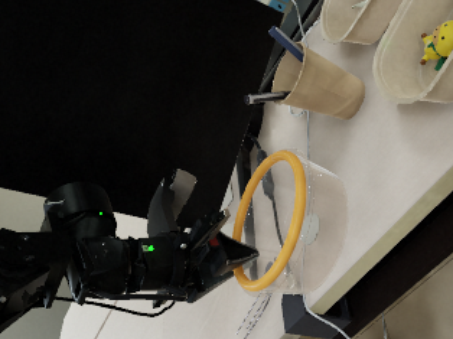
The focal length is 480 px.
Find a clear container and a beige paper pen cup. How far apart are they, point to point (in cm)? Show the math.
Clear container: pixel (283, 194), depth ≈ 59.3 cm
Beige paper pen cup: pixel (322, 87), depth ≈ 54.1 cm
Gap across the image ≈ 13.0 cm
Depth gap = 59.3 − 54.1 = 5.2 cm
Total distance = √(gap across the image² + depth gap²) = √(13.0² + 5.2²) = 14.0 cm
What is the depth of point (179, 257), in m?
0.48
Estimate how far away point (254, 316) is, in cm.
65.3
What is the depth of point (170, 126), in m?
0.70
